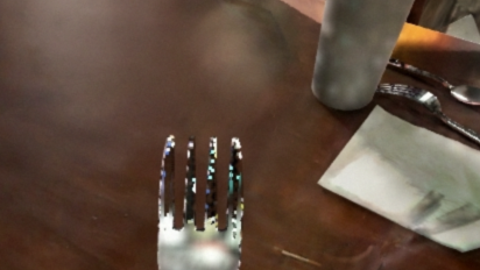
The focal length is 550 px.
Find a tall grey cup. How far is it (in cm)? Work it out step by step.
Position in the image: (381, 11)
Edges: (321, 23), (398, 39)
Apparent size = √((398 - 321)² + (39 - 23)²) = 79 px
True size ≈ 7.9 cm
Depth = focal length · true size / apparent size = 550 · 7.9 / 79 = 55.0 cm
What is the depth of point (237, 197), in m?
0.168
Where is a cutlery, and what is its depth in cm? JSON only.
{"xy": [432, 108], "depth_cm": 61.6}
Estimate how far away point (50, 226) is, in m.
0.526
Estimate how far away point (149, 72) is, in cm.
68.4
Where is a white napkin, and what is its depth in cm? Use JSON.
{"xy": [406, 168], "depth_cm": 57.2}
